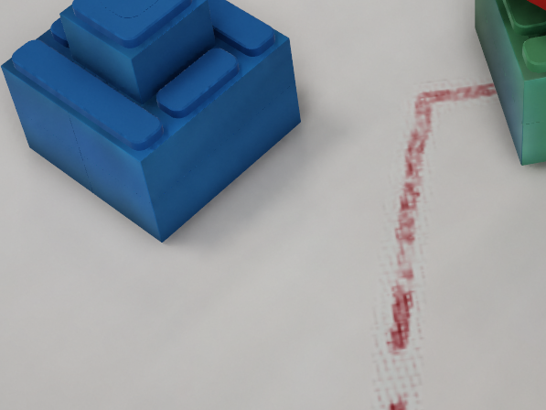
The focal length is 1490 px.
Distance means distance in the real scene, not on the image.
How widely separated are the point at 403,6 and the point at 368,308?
6.4cm

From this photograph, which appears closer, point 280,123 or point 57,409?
point 57,409

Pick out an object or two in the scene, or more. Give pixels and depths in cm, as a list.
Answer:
- blue block [157,140]: 21.7 cm

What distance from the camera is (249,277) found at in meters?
0.224

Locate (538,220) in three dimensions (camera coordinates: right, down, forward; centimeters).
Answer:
(4.0, 0.2, 22.5)

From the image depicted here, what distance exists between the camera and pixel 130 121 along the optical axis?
0.218 m

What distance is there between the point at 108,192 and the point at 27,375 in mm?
32

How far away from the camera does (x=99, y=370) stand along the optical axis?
8.52 inches

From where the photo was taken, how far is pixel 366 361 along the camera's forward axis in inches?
8.36

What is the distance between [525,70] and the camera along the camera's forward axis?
21.8cm

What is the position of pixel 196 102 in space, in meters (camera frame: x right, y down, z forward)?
(-0.011, -0.015, 0.220)

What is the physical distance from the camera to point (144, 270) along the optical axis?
0.227 meters

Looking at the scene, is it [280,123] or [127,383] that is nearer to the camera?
[127,383]

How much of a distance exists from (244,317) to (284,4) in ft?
0.218

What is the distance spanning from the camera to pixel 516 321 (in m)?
0.214

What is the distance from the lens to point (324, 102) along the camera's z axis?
0.804 feet
